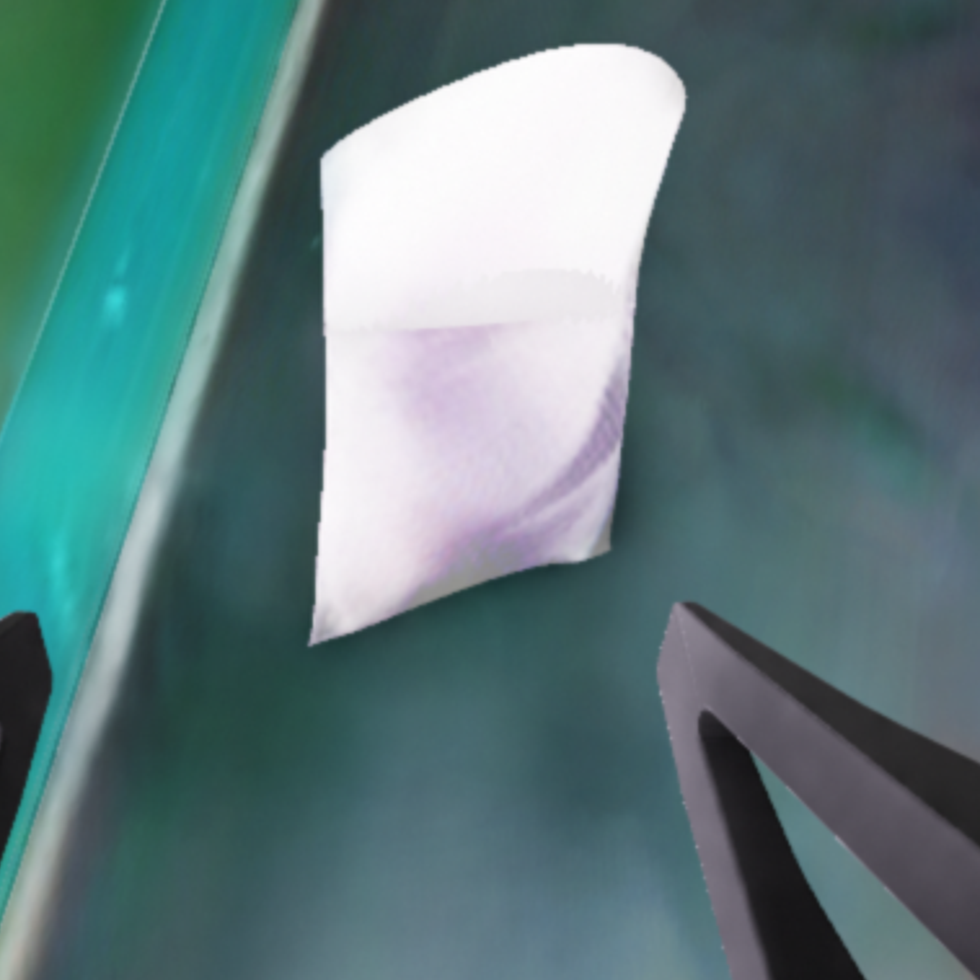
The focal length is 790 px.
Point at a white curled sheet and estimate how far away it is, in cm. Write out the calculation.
Location: (456, 319)
Opposite edges: (491, 578), (504, 62)
Span in pixels = √((504 - 491)² + (578 - 62)²) = 516 px
Physical span ≈ 13.4 cm
Distance from the camera = focal length × physical span / span in pixels = 790 × 13.4 / 516 = 20.5 cm
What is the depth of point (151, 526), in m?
0.244
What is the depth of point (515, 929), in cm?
22.1
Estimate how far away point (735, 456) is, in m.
0.257
